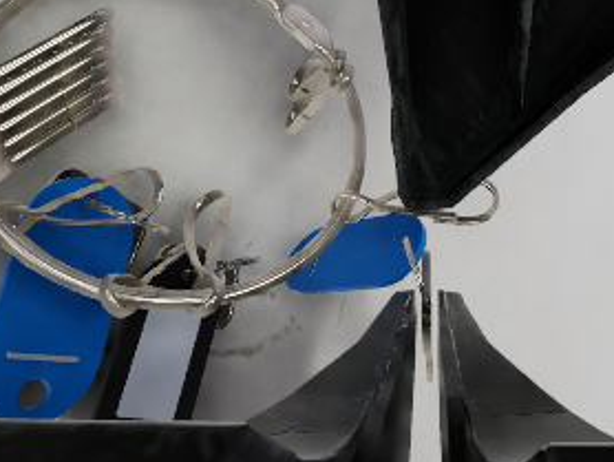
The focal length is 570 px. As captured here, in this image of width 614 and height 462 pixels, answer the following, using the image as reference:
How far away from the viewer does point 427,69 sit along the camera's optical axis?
10.3 centimetres

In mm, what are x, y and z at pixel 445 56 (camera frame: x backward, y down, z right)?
(-100, -33, 26)

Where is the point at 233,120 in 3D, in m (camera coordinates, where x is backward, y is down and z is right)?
(-0.165, -0.032, -0.020)

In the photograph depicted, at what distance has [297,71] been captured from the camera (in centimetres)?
17.5

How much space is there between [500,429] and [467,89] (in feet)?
0.206

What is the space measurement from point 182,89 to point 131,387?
7.3 cm

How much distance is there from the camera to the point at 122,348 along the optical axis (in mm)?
136

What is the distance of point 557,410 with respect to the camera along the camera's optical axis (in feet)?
0.239

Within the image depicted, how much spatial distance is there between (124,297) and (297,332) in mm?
75

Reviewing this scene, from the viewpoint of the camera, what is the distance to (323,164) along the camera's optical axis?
7.46 inches

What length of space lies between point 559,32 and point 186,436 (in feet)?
0.298

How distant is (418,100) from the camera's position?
107 mm

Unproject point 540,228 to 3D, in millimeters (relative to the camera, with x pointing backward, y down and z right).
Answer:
(-311, -1, 135)

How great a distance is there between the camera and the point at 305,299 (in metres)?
0.182

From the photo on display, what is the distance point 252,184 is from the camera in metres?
0.169

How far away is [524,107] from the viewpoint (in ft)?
0.336

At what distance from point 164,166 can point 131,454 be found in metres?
0.122
